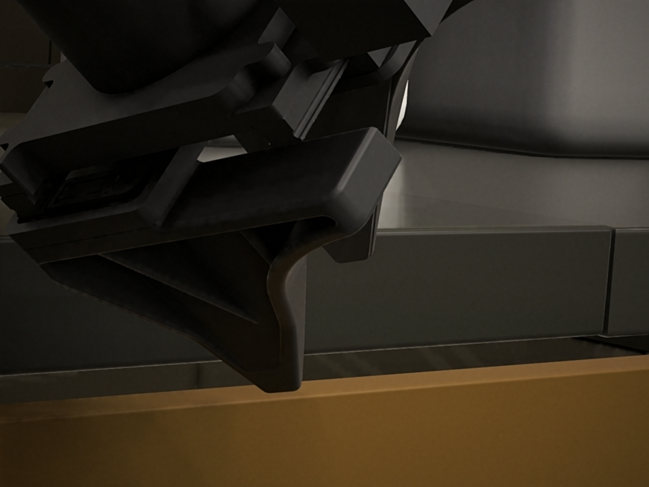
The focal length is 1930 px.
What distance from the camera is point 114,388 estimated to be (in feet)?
3.491

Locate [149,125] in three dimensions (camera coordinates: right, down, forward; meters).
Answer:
(-0.035, -0.024, 0.388)

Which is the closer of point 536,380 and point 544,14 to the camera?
point 536,380

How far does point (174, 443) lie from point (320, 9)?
21.3 cm

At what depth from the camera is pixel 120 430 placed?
19.69 inches

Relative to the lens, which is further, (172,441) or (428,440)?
(428,440)

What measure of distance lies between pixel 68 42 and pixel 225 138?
58.1 cm

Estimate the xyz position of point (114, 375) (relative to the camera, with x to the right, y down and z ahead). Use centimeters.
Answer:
(-11.6, 7.3, 106.3)

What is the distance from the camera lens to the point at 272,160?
0.391m

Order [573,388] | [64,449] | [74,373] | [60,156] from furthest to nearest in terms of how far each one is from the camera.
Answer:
[74,373] > [573,388] > [64,449] > [60,156]

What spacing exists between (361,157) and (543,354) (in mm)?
527

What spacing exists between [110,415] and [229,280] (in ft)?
0.247

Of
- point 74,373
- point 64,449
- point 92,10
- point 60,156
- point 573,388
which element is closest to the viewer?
point 92,10

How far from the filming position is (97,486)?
498 mm

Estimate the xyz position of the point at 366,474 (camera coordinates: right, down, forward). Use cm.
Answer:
(1.2, 6.7, 55.6)

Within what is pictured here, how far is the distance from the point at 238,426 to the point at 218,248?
0.105m

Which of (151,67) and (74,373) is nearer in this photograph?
(151,67)

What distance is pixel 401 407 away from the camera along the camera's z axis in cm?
56.1

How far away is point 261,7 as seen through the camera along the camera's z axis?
1.267ft

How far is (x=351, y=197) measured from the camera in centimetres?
36.9

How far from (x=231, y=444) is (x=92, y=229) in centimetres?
12.9

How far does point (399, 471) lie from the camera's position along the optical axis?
1.851 feet

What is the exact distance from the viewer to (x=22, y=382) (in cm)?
102.6
